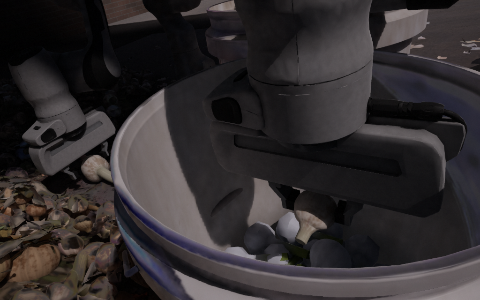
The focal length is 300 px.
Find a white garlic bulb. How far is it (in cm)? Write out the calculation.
Position in the image: (313, 203)
Endpoints: (294, 216), (334, 222)
Size in the image = √((334 − 294)² + (222 − 216)²) = 40 px
True size ≈ 3.9 cm
Distance = focal length × true size / size in the image = 300 × 3.9 / 40 = 29.2 cm
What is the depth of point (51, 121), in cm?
64.2
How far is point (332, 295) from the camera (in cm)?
10.6
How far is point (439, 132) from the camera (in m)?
0.196
